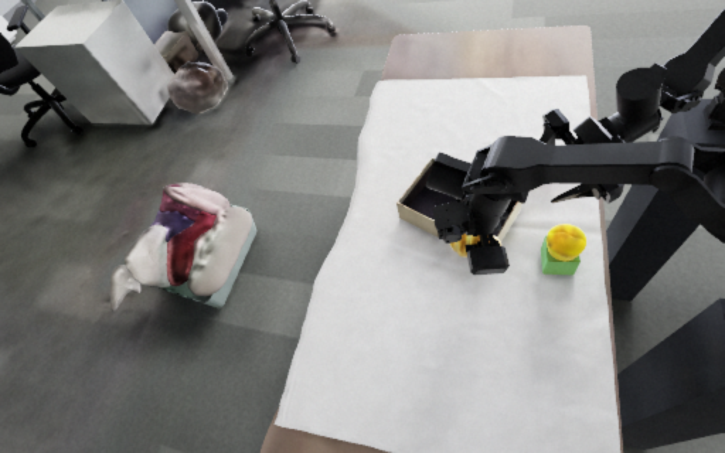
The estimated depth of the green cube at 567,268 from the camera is 0.81 metres.
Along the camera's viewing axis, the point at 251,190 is 2.21 metres out.
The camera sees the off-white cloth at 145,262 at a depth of 1.82 metres.
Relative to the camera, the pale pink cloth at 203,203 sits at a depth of 1.91 metres.
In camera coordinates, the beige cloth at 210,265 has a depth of 1.72 metres.
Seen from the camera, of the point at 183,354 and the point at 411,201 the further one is the point at 183,354.
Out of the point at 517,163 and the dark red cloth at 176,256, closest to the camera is the point at 517,163.
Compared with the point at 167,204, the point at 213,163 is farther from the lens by 0.38 metres.
